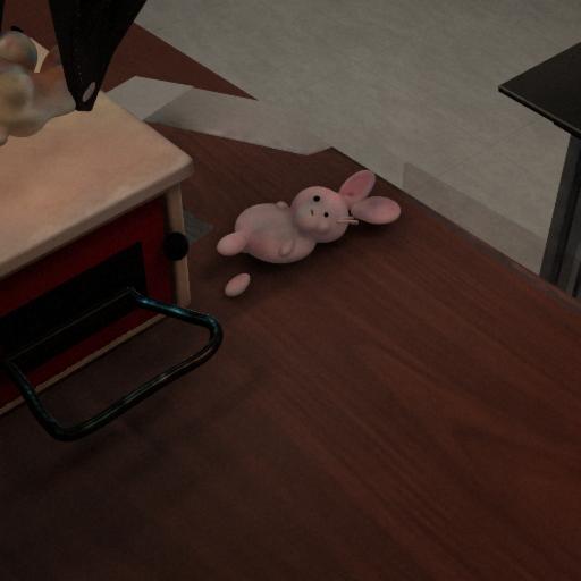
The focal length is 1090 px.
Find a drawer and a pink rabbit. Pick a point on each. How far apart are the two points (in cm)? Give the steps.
Drawer: at (133, 269), depth ≈ 56.2 cm
Pink rabbit: at (270, 241), depth ≈ 62.0 cm
Gap in the image plane ≈ 7.2 cm
Depth gap = 62.0 - 56.2 = 5.8 cm
Total distance = √(gap in the image plane² + depth gap²) = √(7.2² + 5.8²) = 9.2 cm
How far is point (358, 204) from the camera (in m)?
0.645
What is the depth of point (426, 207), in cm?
67.4
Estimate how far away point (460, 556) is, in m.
0.499
